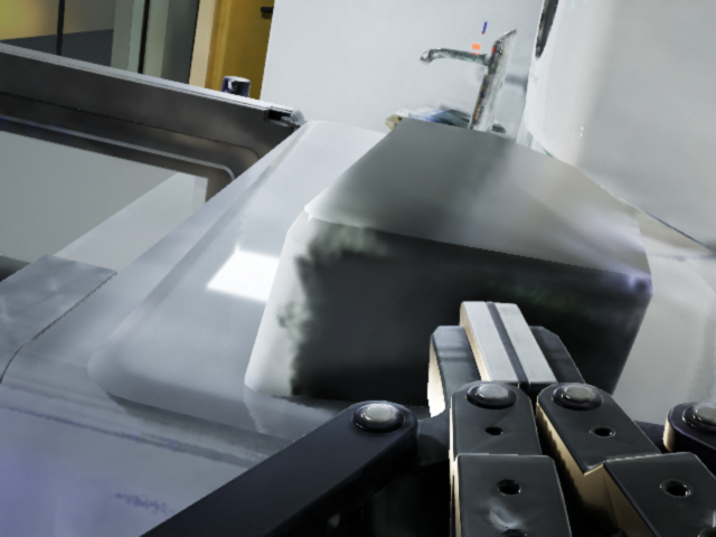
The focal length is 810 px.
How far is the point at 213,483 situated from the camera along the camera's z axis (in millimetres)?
213

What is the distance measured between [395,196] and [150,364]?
8.5 cm

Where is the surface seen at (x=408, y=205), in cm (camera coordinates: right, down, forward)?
(1.5, -1.8, 23.6)

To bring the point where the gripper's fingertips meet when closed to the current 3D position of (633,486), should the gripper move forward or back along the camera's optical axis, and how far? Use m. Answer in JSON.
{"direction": "back", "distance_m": 0.075}

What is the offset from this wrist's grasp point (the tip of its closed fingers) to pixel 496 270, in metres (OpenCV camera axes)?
(0.011, -0.016, 0.047)

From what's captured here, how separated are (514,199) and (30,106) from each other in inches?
18.95

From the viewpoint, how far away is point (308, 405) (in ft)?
0.723

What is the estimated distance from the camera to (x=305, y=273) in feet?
0.685

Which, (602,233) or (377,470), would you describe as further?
(602,233)

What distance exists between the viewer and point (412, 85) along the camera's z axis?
177.2cm

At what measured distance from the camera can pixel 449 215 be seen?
237 millimetres

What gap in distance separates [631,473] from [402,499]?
3.4cm

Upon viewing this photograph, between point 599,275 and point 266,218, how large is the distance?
17.6 cm

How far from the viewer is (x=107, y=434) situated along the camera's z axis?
21.3 centimetres

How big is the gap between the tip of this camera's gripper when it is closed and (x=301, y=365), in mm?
64

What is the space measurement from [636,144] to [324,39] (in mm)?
1397

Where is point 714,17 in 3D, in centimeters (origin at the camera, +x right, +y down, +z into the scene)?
(18.3, -12.9, 41.7)

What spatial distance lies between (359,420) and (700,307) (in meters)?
0.294

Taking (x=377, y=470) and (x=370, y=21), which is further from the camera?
(x=370, y=21)

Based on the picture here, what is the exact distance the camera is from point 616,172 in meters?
0.461

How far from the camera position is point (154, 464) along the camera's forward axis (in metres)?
0.214

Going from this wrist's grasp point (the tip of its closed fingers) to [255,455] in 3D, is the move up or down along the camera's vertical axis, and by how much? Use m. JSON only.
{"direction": "down", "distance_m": 0.032}

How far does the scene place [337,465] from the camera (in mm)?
108

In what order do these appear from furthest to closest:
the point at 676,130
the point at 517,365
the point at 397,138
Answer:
the point at 676,130 > the point at 397,138 > the point at 517,365

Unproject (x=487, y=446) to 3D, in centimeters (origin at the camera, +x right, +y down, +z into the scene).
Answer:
(1.8, 2.4, 11.1)

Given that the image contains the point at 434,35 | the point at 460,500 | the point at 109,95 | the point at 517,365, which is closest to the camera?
the point at 460,500

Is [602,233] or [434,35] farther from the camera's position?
[434,35]
